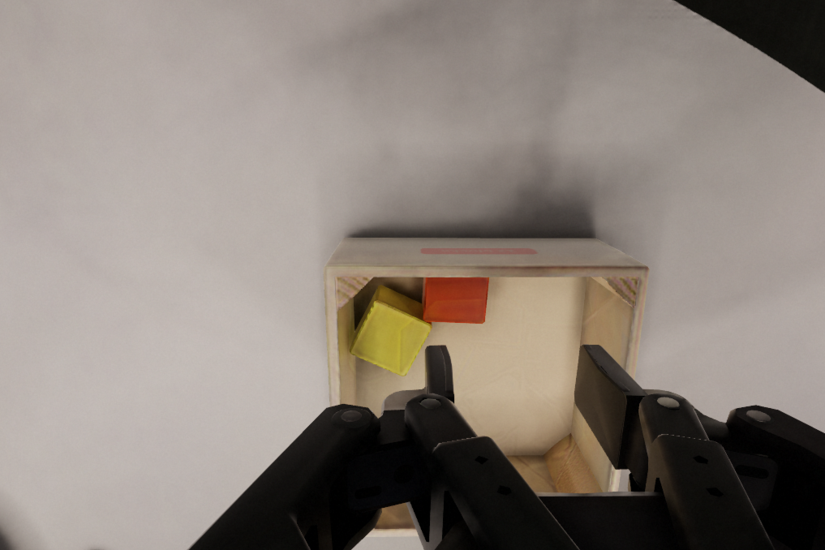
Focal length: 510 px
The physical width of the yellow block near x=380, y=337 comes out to three centimetres.
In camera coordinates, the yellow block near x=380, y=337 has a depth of twenty-four centimetres.
